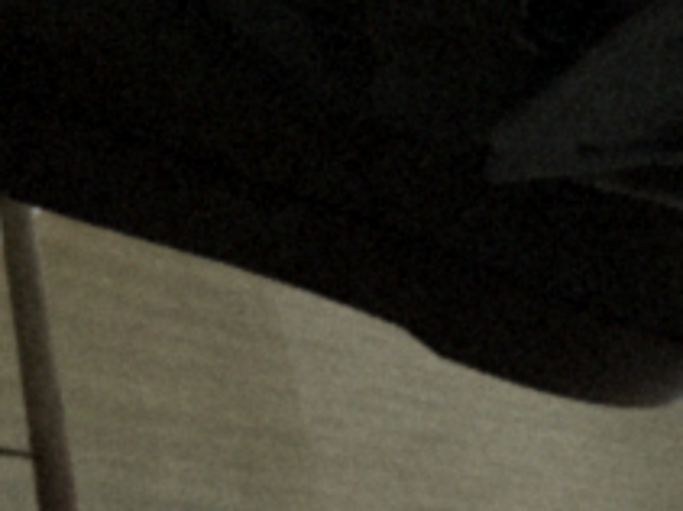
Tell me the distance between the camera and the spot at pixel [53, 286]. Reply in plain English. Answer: Measured from the camera, the spot at pixel [53, 286] is 1265mm away.
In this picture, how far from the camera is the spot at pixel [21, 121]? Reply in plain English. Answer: The range from the camera to the spot at pixel [21, 121] is 231mm.
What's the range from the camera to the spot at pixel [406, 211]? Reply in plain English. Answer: The z-distance from the camera to the spot at pixel [406, 211] is 259mm.
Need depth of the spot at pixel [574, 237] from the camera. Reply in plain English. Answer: The spot at pixel [574, 237] sits 269mm from the camera.
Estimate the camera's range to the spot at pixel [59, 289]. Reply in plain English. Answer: Looking through the camera, the spot at pixel [59, 289] is about 1269mm away.
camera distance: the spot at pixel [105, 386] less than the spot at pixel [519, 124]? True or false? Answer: false
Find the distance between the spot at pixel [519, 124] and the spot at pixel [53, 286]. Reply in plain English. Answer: The straight-line distance between the spot at pixel [519, 124] and the spot at pixel [53, 286] is 1061mm.
